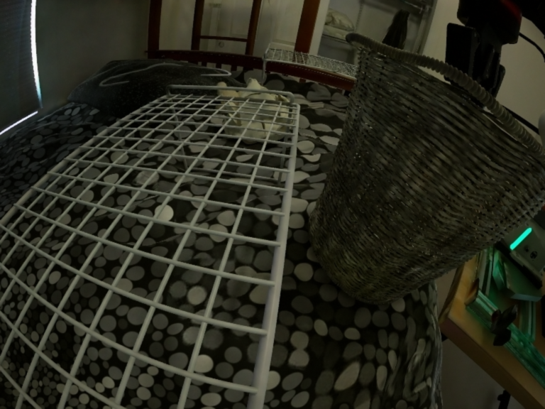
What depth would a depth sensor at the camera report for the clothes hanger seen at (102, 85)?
0.507 meters from the camera.
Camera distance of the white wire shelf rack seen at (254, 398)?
Close to 0.071 meters.
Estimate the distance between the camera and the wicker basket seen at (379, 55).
Roughly 0.147 meters.
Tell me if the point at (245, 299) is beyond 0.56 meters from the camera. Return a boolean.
False
